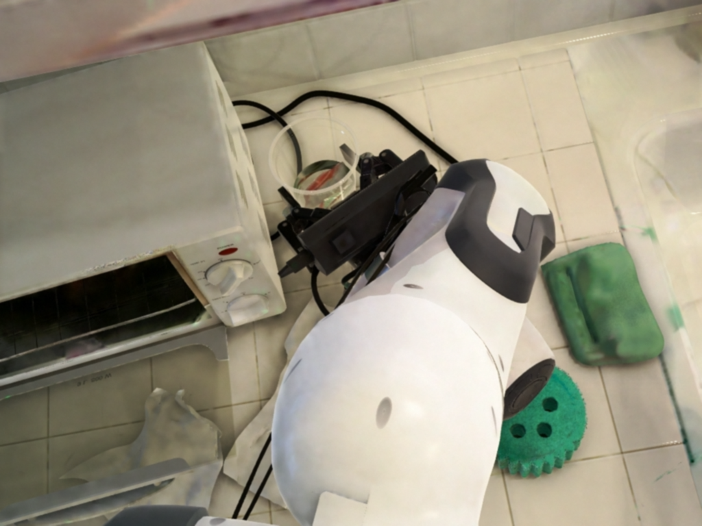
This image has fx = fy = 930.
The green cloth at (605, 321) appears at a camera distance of 89.7 centimetres.
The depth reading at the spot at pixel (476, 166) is 68.6 centimetres.
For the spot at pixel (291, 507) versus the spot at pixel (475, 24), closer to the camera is the spot at pixel (291, 507).
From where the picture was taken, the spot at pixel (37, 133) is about 86.1 centimetres away.
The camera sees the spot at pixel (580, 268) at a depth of 92.5 centimetres.
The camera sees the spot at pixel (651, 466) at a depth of 85.3 centimetres.
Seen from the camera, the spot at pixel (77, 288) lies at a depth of 97.0 centimetres.
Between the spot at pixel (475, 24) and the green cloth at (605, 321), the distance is 35.9 centimetres.
